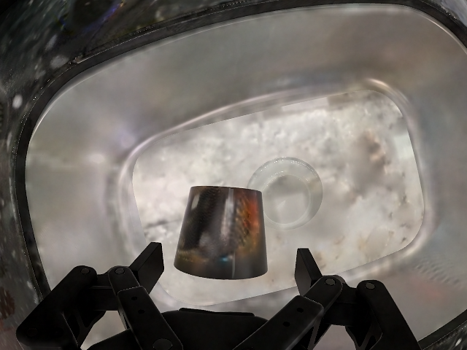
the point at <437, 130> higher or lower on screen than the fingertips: higher
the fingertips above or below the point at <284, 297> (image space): above
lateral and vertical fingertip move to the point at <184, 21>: 0.03 m left, then 0.16 m up
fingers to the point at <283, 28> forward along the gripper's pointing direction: 0.04 m
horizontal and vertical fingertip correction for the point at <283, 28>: 0.04 m right, then 0.17 m up
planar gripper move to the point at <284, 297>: 0.06 m right, then 0.12 m down
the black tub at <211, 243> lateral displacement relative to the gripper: 0.02 m left
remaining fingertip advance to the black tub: 0.04 m
